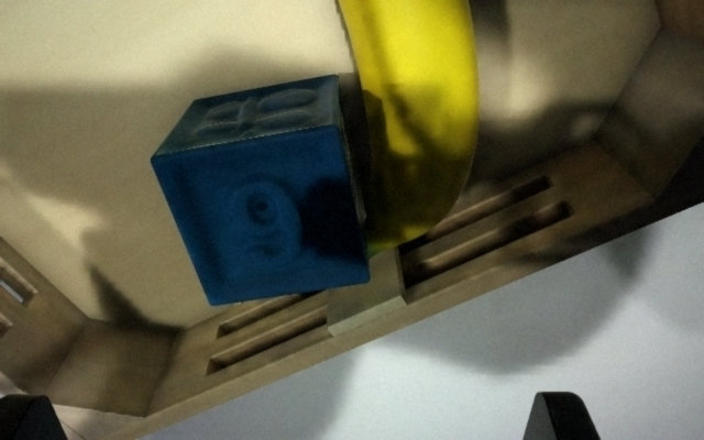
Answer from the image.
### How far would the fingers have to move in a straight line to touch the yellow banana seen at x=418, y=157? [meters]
Roughly 0.081 meters

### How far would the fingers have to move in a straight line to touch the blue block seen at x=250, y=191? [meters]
Roughly 0.062 meters

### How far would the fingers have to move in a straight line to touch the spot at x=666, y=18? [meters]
Roughly 0.164 meters

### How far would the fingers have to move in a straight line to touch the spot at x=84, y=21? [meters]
Roughly 0.144 meters

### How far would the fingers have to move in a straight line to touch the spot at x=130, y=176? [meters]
Roughly 0.135 meters

